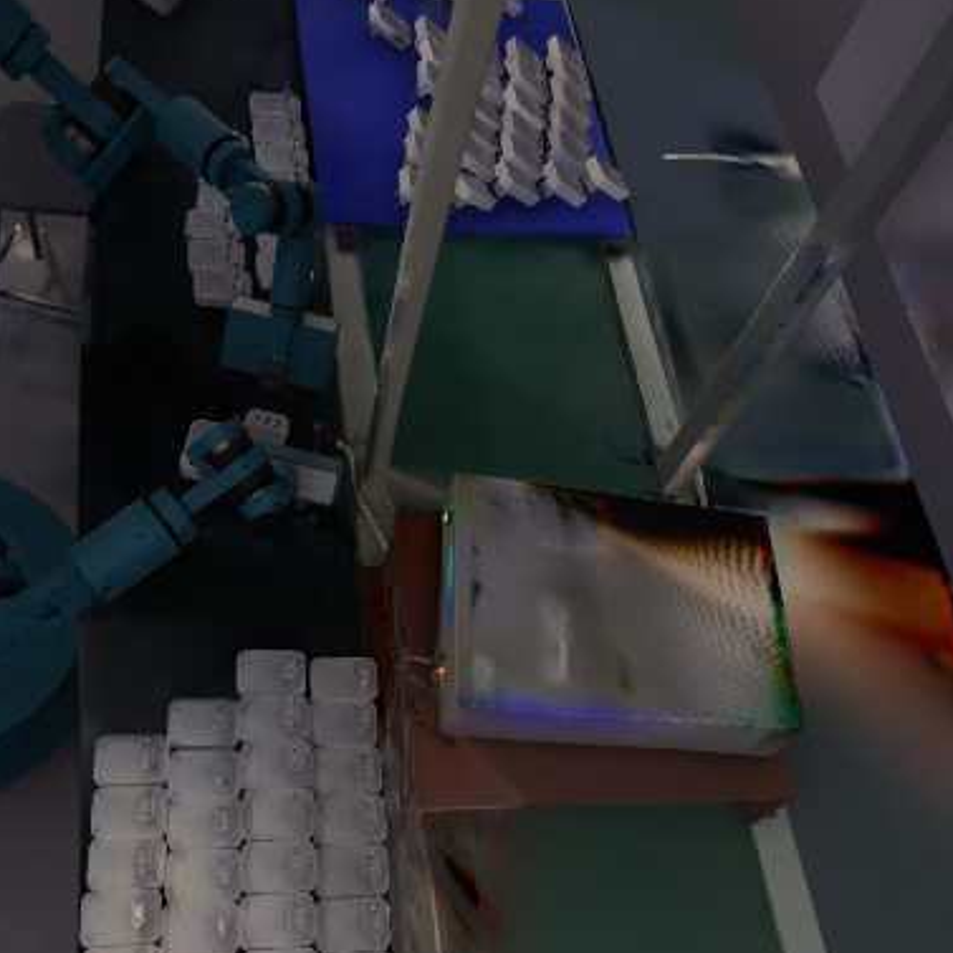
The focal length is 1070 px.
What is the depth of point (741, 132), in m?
2.08
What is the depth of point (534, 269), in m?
1.80
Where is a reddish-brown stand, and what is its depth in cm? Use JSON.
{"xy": [537, 772], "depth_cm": 122.6}
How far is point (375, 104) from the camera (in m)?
1.90
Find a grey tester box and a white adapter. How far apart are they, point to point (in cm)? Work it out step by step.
Grey tester box: at (559, 592), depth ≈ 124.4 cm
White adapter: at (107, 820), depth ≈ 122.2 cm
Gap across the image ≈ 57.8 cm
Depth gap = 124.4 - 122.2 = 2.2 cm
Total distance = sqrt(gap across the image^2 + depth gap^2) = sqrt(57.8^2 + 2.2^2) = 57.8 cm
